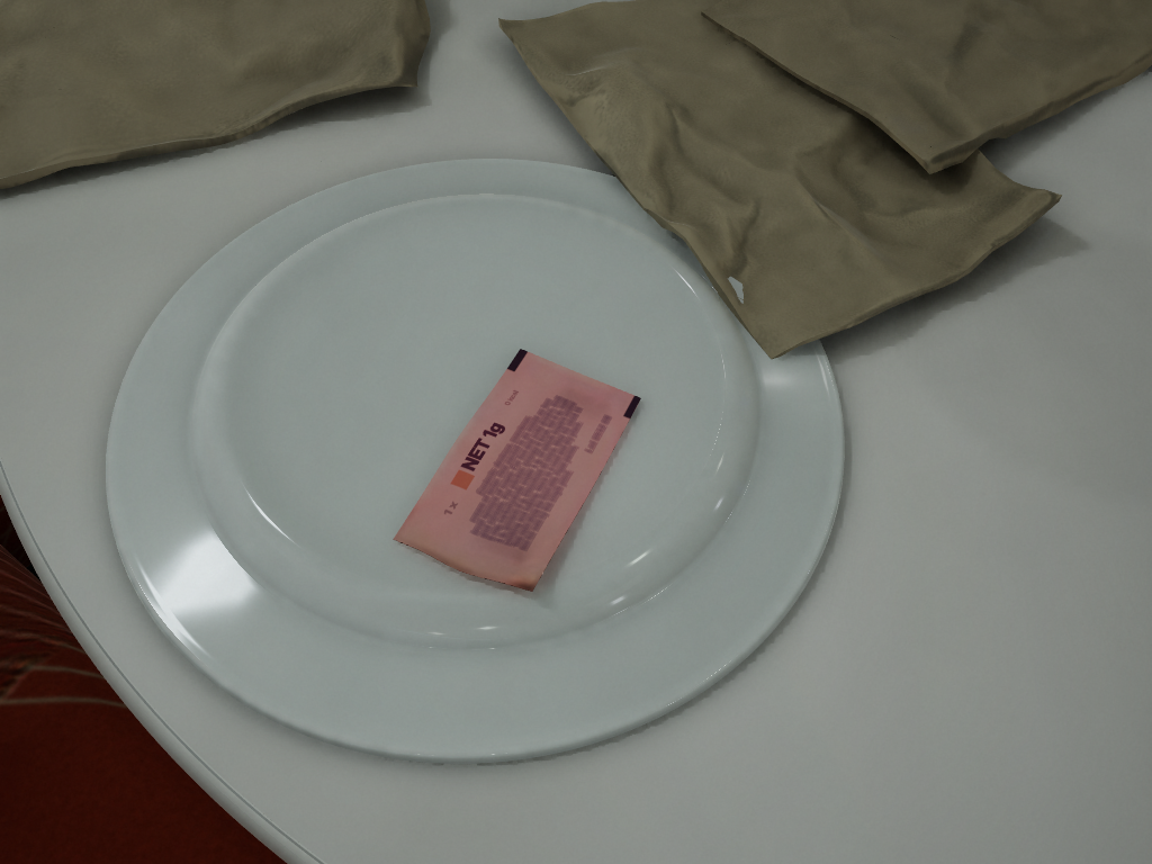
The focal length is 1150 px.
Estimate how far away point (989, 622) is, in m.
0.27
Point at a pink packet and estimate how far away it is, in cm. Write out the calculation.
Position in the image: (514, 450)
Edge pixels: (459, 435), (581, 506)
Size in the image = sqrt((581 - 459)**2 + (506 - 435)**2) = 141 px
True size ~ 3.5 cm
Distance from the camera = focal length * true size / size in the image = 1150 * 3.5 / 141 = 28.5 cm
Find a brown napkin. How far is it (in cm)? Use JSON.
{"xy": [664, 97], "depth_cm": 35.9}
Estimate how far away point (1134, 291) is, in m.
0.33
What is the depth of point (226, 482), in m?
0.27
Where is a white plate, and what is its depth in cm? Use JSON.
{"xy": [272, 519], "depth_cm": 26.6}
